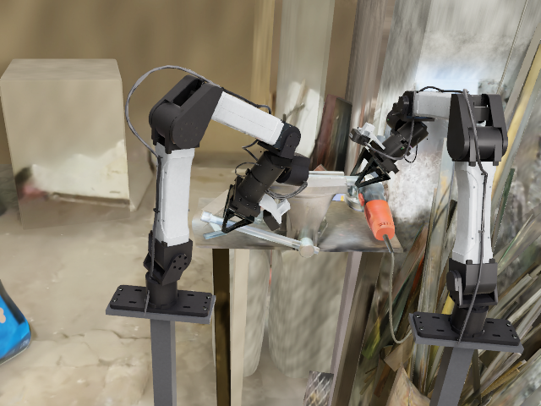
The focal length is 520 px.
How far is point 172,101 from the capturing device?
924mm

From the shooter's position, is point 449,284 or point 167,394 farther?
point 167,394

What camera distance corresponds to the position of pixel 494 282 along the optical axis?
1.00 m

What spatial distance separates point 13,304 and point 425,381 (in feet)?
5.44

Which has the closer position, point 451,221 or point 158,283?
point 158,283

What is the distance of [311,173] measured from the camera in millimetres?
1291

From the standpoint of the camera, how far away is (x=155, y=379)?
3.756ft

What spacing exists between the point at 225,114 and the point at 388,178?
0.48 metres

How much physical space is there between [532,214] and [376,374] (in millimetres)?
741

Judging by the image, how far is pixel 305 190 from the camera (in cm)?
124.5

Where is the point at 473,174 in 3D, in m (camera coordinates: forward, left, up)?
(0.973, -0.379, 0.053)

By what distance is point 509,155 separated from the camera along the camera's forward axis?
143.0 centimetres

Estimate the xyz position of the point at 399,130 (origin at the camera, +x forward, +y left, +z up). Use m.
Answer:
(1.244, -0.307, 0.172)

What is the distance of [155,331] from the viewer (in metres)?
1.08

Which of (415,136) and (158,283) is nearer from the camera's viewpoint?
(158,283)

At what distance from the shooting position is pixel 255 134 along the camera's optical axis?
1021 mm

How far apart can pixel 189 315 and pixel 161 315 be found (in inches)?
2.24
